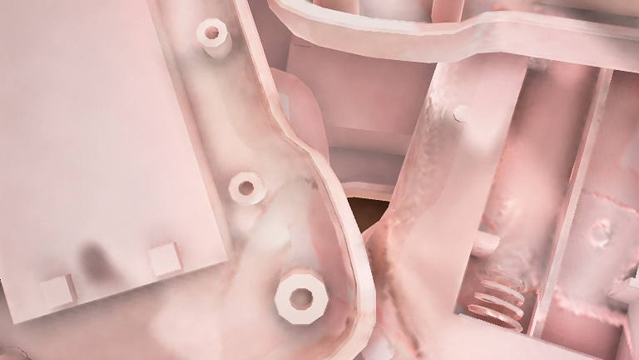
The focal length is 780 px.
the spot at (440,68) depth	11 cm
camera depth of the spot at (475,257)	11 cm
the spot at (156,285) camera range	10 cm
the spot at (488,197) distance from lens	11 cm
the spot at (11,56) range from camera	9 cm
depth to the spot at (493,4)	10 cm
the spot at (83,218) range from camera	9 cm
